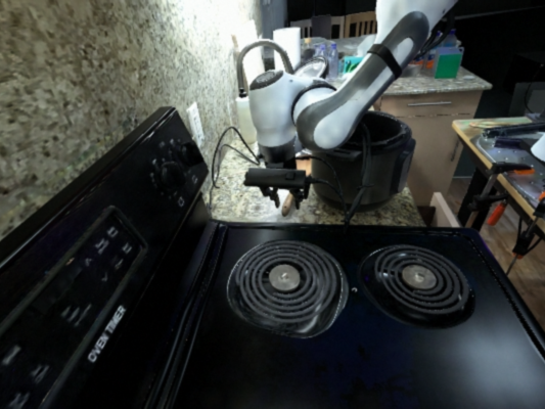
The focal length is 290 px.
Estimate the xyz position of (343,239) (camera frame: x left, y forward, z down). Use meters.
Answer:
(-0.149, 0.634, 0.076)

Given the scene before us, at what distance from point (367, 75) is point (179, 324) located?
1.668 ft

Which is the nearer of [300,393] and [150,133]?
[300,393]

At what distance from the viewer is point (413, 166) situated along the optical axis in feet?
5.906

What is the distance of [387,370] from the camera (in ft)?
1.371

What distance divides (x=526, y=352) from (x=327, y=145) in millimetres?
415

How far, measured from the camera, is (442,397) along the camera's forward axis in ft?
1.280

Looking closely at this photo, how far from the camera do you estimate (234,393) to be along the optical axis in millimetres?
400

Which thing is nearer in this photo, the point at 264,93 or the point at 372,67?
the point at 372,67

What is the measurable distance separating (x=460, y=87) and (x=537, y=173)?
0.897 metres

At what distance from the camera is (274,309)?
53.7 centimetres

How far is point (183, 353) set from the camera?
17.36 inches

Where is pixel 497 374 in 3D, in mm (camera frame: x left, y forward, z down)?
(-299, 410, 228)

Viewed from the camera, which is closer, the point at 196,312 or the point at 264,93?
the point at 196,312

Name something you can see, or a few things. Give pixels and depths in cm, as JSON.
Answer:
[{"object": "kitchen drawer", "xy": [400, 108], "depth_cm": 160.3}, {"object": "burner knob", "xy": [172, 177], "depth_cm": 45.4}]

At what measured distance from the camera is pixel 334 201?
2.517 ft

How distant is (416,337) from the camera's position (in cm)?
45.4

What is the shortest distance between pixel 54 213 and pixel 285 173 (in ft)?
1.381
